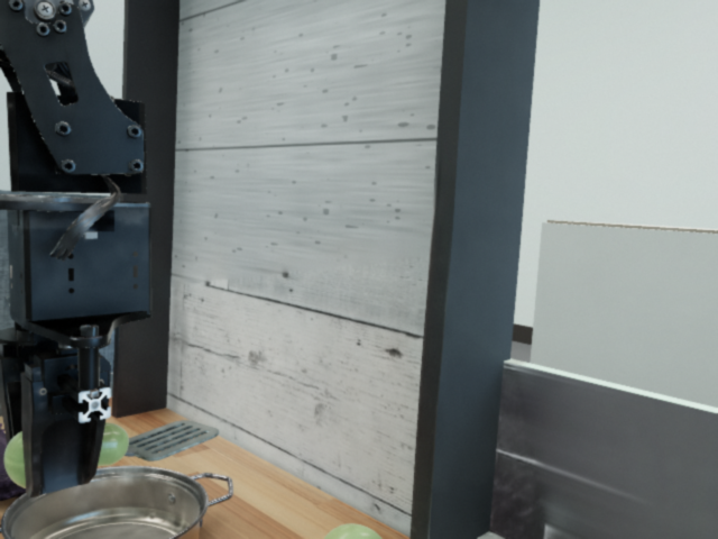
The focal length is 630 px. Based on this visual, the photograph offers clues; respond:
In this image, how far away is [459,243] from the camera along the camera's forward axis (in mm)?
288

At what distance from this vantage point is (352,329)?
15.56 inches

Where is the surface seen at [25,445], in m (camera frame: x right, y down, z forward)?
(-0.119, 0.063, 0.226)

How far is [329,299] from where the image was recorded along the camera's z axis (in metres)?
0.410

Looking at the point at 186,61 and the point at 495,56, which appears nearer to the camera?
the point at 495,56

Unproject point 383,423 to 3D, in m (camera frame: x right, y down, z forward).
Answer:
(0.014, 0.092, 0.379)

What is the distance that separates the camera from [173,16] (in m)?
0.527

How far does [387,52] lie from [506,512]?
0.263 metres

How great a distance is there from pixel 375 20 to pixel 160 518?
315 millimetres

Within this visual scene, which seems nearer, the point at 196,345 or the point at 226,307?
the point at 226,307

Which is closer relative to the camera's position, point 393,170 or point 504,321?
point 504,321

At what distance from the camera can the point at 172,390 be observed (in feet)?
1.833

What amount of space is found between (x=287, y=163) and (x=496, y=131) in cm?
17.7

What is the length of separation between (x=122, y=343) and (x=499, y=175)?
361 mm

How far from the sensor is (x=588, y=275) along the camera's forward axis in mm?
855

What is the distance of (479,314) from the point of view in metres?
0.308

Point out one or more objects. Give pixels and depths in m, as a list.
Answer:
- spatula (140, 444): 0.280 m

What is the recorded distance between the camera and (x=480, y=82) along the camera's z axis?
0.942 feet
